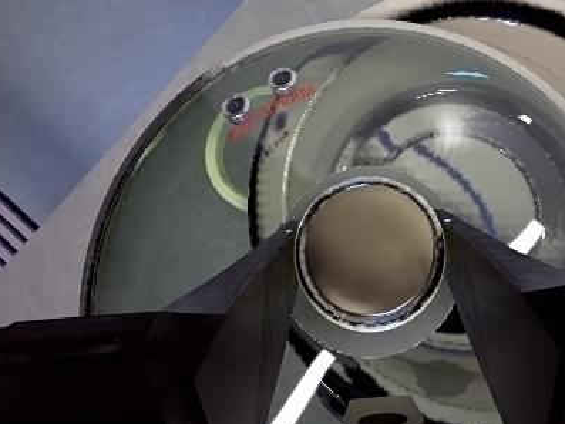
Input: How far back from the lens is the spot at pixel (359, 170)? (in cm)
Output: about 14.8 cm
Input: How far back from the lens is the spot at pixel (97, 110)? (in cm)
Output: about 131.2 cm
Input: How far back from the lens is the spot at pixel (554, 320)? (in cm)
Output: about 6.5 cm
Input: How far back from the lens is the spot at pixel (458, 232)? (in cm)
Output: about 10.3 cm
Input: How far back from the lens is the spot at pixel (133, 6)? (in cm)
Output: about 134.2 cm
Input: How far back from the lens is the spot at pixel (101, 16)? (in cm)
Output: about 136.1 cm
